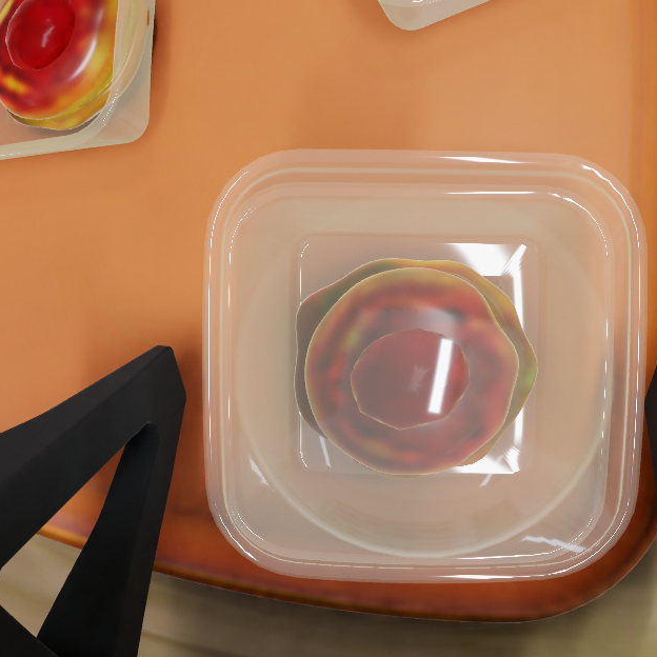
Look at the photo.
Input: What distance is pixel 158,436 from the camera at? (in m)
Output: 0.107 m
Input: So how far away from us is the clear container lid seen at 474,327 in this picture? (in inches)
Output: 3.3 in
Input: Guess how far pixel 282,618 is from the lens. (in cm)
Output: 14.6 cm
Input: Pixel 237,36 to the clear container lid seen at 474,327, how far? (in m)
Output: 0.094 m
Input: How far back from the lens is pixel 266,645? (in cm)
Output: 14.7 cm
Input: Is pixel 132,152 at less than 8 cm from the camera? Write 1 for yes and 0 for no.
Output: 0
